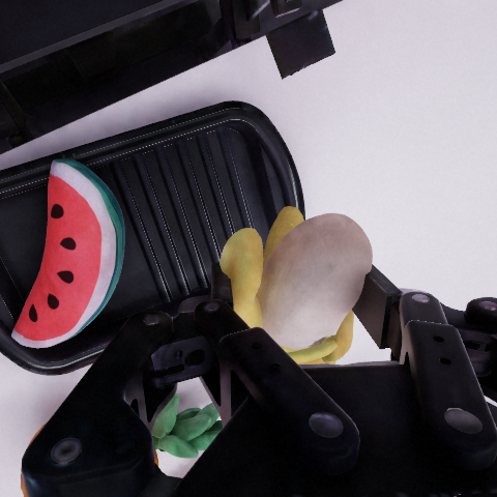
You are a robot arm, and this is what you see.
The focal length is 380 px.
[request] what sideways move puts the gripper in line with the watermelon plush toy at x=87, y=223, in m? Count right as positive.
[reply] -0.111
[request] The watermelon plush toy: still ahead of the fingertips after they advance 0.04 m in the direction they face?
[reply] Yes.
